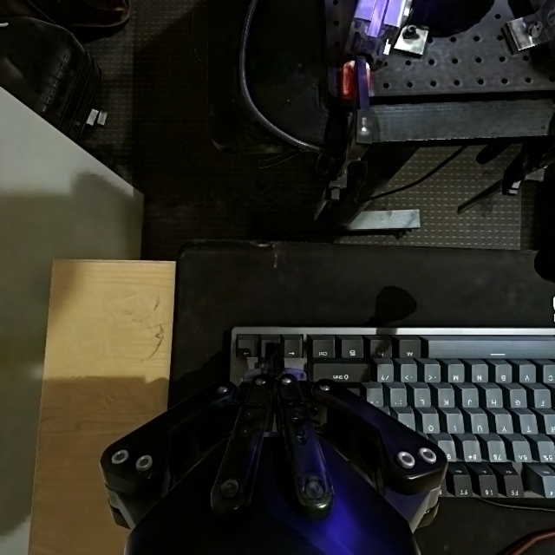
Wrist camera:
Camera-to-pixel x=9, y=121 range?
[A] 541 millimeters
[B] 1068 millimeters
[A] 541 millimeters
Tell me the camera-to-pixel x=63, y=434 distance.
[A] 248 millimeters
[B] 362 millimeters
[A] 248 millimeters
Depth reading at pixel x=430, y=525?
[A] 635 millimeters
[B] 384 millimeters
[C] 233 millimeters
[C] 233 millimeters
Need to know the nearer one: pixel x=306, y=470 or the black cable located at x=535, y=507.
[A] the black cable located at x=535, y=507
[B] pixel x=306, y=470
[B] pixel x=306, y=470
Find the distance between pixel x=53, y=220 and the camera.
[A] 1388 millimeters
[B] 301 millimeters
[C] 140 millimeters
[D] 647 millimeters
[D] 647 millimeters
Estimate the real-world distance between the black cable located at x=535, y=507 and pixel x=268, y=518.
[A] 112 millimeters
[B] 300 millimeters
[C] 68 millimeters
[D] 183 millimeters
[B] 300 millimeters
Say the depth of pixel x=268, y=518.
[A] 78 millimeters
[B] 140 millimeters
[A] 78 millimeters
